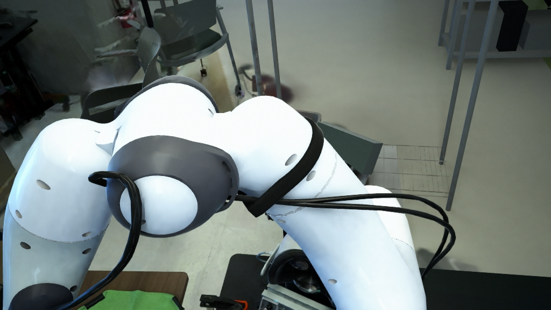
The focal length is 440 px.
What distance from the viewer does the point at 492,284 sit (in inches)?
39.72

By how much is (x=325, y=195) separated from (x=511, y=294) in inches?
29.62

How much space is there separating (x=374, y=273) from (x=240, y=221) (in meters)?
1.797

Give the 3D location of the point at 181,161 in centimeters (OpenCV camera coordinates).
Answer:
(-8.2, 0.6, 38.1)

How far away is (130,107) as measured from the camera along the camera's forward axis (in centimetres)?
48.0

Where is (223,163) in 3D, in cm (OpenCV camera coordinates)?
(-4.9, 0.8, 41.2)

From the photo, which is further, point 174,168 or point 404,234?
point 404,234

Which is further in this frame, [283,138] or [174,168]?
[283,138]

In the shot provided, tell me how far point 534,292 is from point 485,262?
41.00 inches

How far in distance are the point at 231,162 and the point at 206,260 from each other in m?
1.774

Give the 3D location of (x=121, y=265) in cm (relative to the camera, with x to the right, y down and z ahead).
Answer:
(-13.7, 9.8, 39.1)

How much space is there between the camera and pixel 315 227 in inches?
19.24

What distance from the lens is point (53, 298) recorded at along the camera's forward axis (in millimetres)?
471

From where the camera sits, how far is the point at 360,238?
505mm

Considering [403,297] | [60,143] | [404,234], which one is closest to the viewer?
[60,143]

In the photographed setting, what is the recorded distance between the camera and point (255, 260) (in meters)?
1.114

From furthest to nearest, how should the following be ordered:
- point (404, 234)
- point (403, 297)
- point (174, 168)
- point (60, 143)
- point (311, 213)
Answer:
1. point (404, 234)
2. point (403, 297)
3. point (311, 213)
4. point (60, 143)
5. point (174, 168)

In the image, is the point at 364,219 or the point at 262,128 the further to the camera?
the point at 364,219

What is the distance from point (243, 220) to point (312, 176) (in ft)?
6.069

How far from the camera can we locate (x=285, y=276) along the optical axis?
3.199 feet

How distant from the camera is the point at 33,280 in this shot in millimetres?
467

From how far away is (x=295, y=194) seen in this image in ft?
1.510

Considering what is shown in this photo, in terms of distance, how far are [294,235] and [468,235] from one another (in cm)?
182.3
